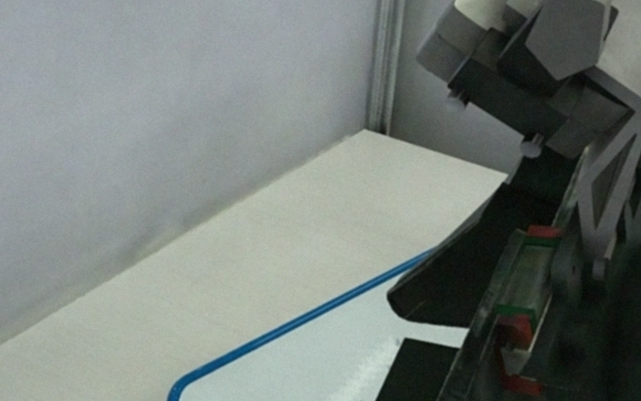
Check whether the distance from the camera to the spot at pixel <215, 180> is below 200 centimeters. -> yes
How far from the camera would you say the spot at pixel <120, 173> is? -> roughly 92.4 centimeters
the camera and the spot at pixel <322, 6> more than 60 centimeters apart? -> yes
